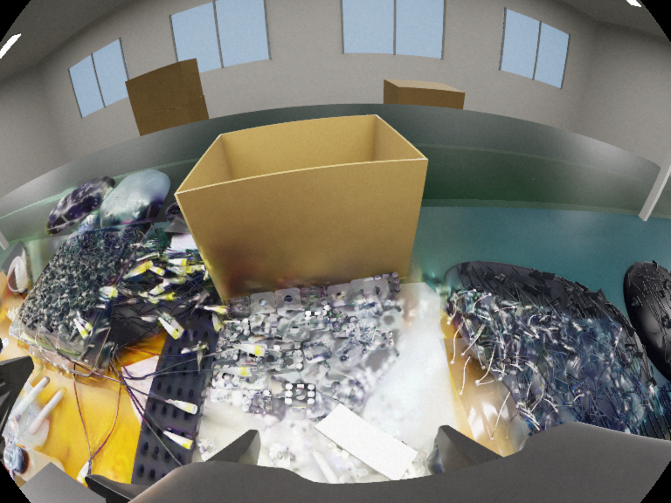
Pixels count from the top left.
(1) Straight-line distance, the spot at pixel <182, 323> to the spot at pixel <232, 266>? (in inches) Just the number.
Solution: 6.2
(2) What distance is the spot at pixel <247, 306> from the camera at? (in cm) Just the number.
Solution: 45.7
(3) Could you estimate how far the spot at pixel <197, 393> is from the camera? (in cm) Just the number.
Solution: 33.9
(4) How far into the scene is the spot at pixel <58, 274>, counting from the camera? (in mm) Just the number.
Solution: 423
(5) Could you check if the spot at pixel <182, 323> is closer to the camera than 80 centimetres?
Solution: Yes.
